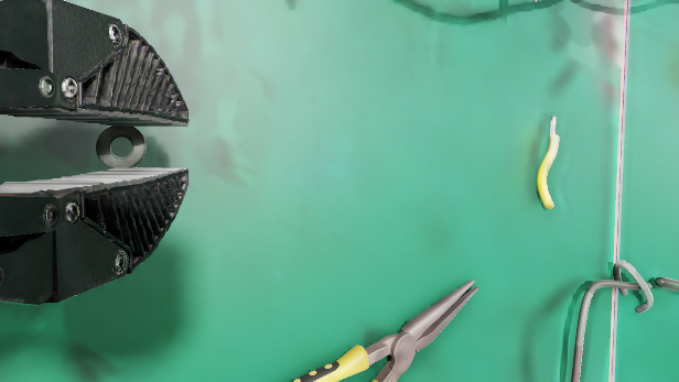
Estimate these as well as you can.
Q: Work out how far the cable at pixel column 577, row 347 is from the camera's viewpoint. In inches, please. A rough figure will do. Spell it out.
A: Fourteen inches
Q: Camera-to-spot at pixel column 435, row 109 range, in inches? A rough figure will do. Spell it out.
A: Thirteen inches
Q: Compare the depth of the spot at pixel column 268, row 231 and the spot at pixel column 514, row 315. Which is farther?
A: The spot at pixel column 514, row 315
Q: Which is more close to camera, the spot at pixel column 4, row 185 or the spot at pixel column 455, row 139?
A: The spot at pixel column 4, row 185
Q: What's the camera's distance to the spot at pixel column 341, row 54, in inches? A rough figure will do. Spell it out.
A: Twelve inches
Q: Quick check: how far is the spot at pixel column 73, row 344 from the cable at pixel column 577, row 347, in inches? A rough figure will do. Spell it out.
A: Twelve inches
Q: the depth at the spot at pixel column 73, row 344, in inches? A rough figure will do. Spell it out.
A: Eleven inches
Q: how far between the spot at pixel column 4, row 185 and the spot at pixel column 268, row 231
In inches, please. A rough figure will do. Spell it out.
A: Six inches
